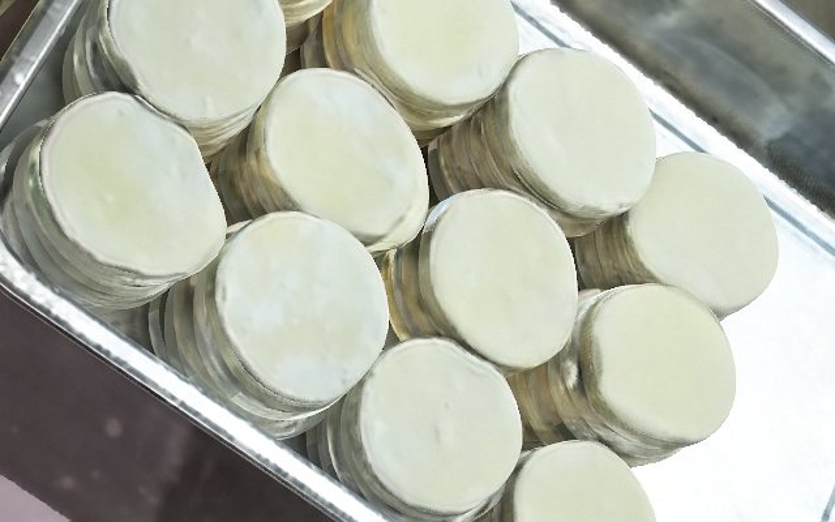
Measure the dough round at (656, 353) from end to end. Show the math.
Actual size ≈ 6.8 cm
Endpoints: (647, 283), (668, 447)
Size in pixels = √((668 - 647)² + (447 - 283)²) = 165 px
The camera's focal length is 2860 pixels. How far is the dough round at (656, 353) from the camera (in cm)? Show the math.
Depth = focal length · actual size / size in pixels = 2860 · 6.8 / 165 = 117.9 cm
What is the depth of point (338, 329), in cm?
108.3
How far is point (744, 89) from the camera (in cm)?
127.6
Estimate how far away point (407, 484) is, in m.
1.081
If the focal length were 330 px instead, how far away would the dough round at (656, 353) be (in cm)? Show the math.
Depth = focal length · actual size / size in pixels = 330 · 6.8 / 165 = 13.6 cm
